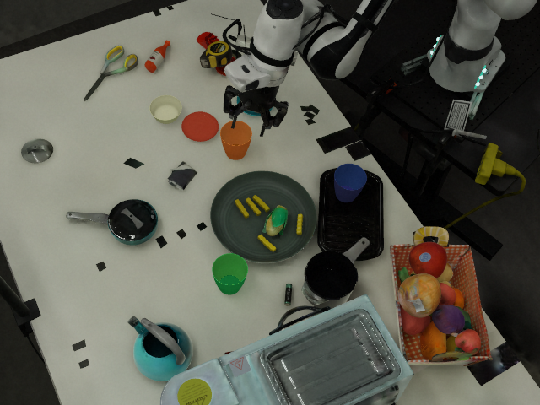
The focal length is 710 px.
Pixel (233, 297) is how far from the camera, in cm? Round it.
160 centimetres
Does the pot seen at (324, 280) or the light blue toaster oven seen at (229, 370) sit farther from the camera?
The pot
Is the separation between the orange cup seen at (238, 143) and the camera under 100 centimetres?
No
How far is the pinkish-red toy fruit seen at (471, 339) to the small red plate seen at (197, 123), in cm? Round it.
86 centimetres
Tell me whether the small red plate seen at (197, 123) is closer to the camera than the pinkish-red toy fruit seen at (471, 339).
No
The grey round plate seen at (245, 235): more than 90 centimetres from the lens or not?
Yes
